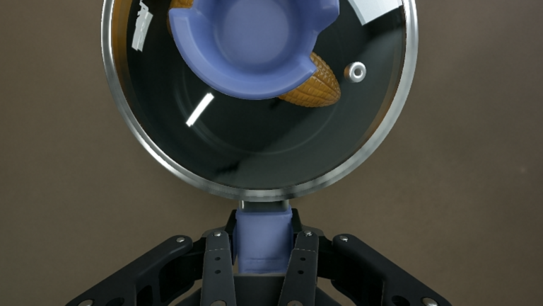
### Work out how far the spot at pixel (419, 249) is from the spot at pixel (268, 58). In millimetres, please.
I'd say 250 mm.

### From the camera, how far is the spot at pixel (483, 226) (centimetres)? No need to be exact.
24 cm.

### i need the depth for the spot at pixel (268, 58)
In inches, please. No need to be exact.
Its depth is about 4 in.

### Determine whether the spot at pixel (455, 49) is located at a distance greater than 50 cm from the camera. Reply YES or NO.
NO

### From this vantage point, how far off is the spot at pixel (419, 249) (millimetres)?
The depth is 247 mm.

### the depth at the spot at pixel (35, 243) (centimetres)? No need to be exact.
I'd estimate 24 cm.

